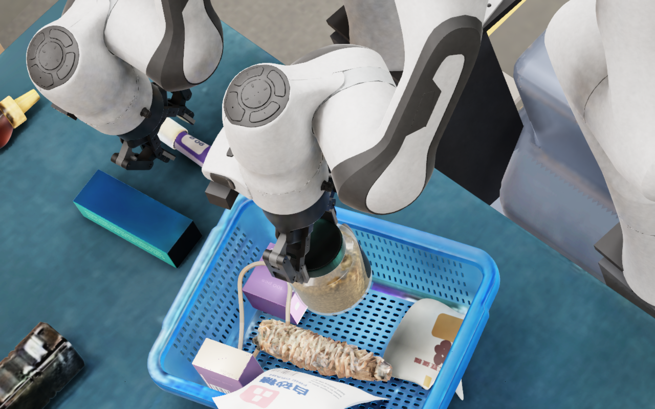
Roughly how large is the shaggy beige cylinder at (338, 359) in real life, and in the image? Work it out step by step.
Actual size ~ 16.5 cm
Edges: (258, 334), (391, 376)
Size in the image = sqrt((391 - 258)**2 + (376 - 334)**2) = 139 px
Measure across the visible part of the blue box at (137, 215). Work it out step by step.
Actual size ~ 6.2 cm
Edges: (125, 239), (149, 196)
Size in the image = sqrt((149 - 125)**2 + (239 - 196)**2) = 49 px
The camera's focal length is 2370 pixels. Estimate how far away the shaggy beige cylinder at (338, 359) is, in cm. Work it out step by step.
Distance = focal length * actual size / size in the image = 2370 * 16.5 / 139 = 281.3 cm
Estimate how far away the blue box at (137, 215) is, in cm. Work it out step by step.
Distance = focal length * actual size / size in the image = 2370 * 6.2 / 49 = 299.9 cm
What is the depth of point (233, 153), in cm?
240.1
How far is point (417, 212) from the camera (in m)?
2.811
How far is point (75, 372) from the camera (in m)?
2.815
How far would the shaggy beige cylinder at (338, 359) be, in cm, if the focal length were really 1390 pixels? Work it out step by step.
Distance = focal length * actual size / size in the image = 1390 * 16.5 / 139 = 165.0 cm
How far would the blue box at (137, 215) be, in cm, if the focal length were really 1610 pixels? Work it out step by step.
Distance = focal length * actual size / size in the image = 1610 * 6.2 / 49 = 203.7 cm
